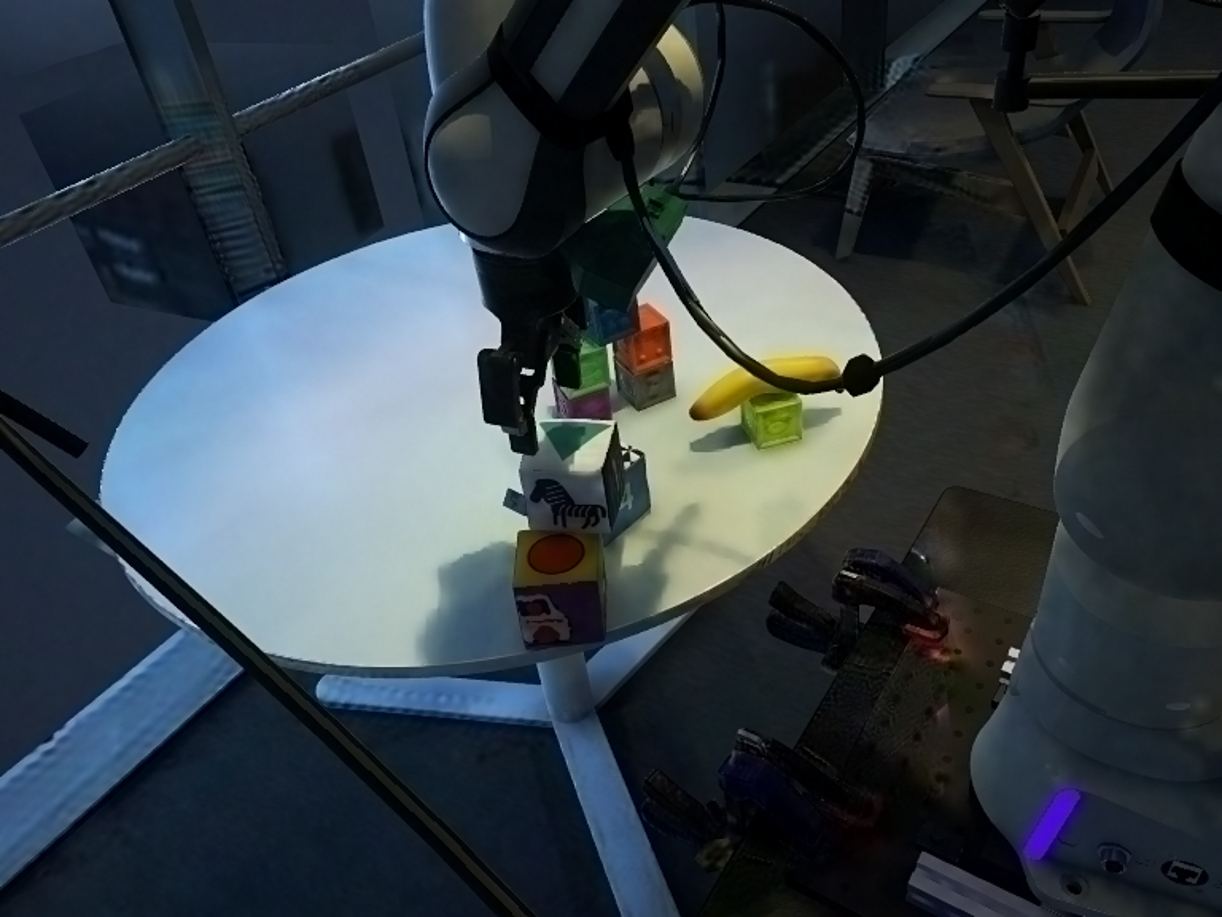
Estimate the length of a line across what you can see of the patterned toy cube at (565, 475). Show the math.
Real span ≈ 10.4 cm
Endpoints: (562, 531), (569, 418)
Span in the image = sqrt((569 - 562)^2 + (531 - 418)^2) = 113 px
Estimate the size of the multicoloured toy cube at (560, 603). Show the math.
Real span ≈ 10.4 cm
Endpoints: (560, 531), (560, 645)
Span in the image = 645 - 531 = 114 px
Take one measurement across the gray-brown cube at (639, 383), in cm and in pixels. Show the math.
Real span ≈ 7.1 cm
Endpoints: (617, 385), (674, 380)
Span in the image = sqrt((674 - 617)^2 + (385 - 380)^2) = 57 px
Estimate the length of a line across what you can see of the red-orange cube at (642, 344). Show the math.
Real span ≈ 7.5 cm
Endpoints: (625, 365), (666, 319)
Span in the image = sqrt((666 - 625)^2 + (365 - 319)^2) = 62 px
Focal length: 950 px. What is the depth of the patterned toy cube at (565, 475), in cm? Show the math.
Depth = focal length * real span / span in the image = 950 * 10.4 / 113 = 87.4 cm
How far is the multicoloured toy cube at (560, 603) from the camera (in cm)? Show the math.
Depth = focal length * real span / span in the image = 950 * 10.4 / 114 = 86.7 cm
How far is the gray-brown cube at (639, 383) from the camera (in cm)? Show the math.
Depth = focal length * real span / span in the image = 950 * 7.1 / 57 = 118.3 cm
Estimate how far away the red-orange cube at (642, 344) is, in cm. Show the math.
Depth = focal length * real span / span in the image = 950 * 7.5 / 62 = 114.9 cm
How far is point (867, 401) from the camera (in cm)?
112.0
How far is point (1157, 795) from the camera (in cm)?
53.7
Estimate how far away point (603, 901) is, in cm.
144.1
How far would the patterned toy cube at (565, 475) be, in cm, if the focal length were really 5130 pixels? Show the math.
Depth = focal length * real span / span in the image = 5130 * 10.4 / 113 = 472.1 cm
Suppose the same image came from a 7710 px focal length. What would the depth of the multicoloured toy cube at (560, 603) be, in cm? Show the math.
Depth = focal length * real span / span in the image = 7710 * 10.4 / 114 = 703.4 cm
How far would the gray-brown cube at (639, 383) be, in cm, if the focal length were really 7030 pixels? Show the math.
Depth = focal length * real span / span in the image = 7030 * 7.1 / 57 = 875.7 cm
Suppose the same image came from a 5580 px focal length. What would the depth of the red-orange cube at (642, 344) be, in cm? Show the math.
Depth = focal length * real span / span in the image = 5580 * 7.5 / 62 = 675.0 cm
